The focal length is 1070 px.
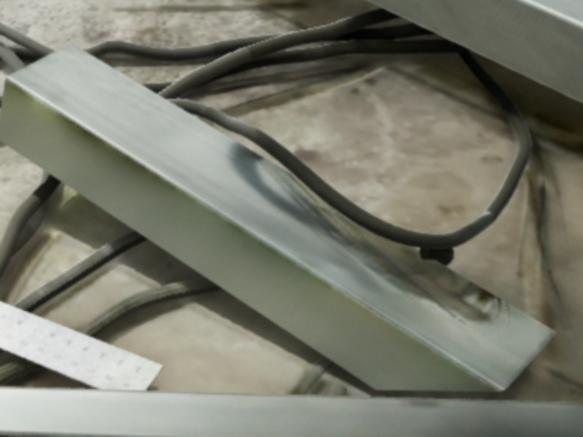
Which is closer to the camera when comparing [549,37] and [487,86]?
[549,37]

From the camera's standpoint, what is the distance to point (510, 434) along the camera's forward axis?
43.7cm

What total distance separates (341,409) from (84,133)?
7.60 inches

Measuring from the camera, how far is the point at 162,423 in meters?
0.451

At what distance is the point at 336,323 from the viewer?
48.9 cm

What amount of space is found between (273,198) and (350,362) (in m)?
0.086

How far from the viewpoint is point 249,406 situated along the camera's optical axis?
0.455 m

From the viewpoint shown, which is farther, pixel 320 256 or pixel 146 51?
pixel 146 51

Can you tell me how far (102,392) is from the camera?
465mm

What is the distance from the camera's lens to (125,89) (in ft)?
1.835

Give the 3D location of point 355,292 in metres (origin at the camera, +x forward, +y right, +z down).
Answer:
(0.477, 0.029, 0.033)

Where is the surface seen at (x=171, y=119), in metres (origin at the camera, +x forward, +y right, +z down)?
(0.547, -0.061, -0.050)

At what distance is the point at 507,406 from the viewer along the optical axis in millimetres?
447

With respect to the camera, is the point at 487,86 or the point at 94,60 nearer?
the point at 94,60

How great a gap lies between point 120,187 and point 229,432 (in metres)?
0.150

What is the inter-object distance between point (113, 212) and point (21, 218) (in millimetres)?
60

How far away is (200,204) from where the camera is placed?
1.661 ft
